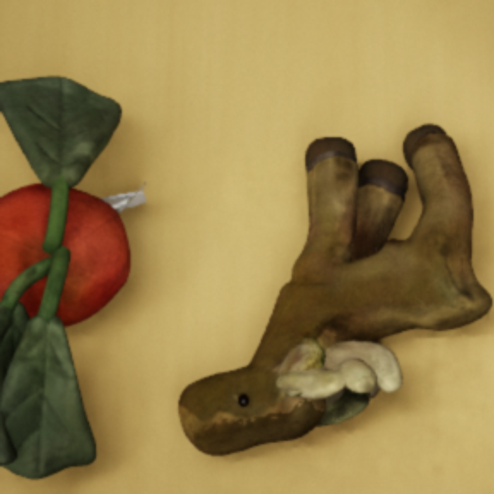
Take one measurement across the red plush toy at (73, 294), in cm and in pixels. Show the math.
Real size ~ 21.1 cm
Endpoints: (73, 81), (73, 466)
Size in the image = 466 - 81 = 385 px
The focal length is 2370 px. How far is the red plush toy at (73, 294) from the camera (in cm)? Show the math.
Depth = focal length * real size / size in the image = 2370 * 21.1 / 385 = 129.9 cm
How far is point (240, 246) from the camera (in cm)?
128.7
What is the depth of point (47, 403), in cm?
118.9
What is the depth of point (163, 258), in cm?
128.3
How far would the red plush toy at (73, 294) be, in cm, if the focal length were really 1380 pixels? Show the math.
Depth = focal length * real size / size in the image = 1380 * 21.1 / 385 = 75.6 cm
